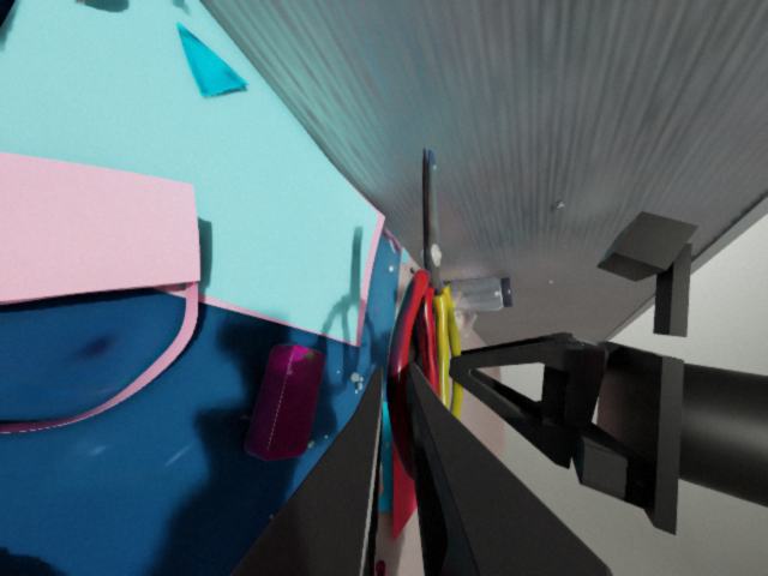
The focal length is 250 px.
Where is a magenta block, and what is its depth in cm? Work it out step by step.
Position in the image: (282, 395)
Edge pixels: (258, 395), (314, 412)
Size in the image = sqrt((314 - 258)**2 + (412 - 395)**2) = 59 px
Real size ~ 5.0 cm
Depth = focal length * real size / size in the image = 250 * 5.0 / 59 = 21.2 cm
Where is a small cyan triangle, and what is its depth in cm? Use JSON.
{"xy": [202, 55], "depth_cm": 19.1}
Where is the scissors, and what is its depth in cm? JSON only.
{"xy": [431, 342], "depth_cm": 13.6}
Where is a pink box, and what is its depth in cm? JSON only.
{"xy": [139, 233], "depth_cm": 12.2}
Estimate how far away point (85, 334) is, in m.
0.133
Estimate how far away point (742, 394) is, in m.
0.107
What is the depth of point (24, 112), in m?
0.119
